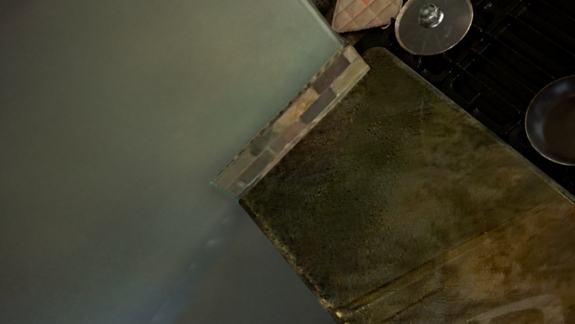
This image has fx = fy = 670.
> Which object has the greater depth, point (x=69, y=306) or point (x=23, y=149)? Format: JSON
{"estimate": "point (x=69, y=306)"}
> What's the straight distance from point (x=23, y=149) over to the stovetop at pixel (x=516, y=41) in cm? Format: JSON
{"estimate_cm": 109}
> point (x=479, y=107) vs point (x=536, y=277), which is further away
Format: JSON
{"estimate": "point (x=479, y=107)"}
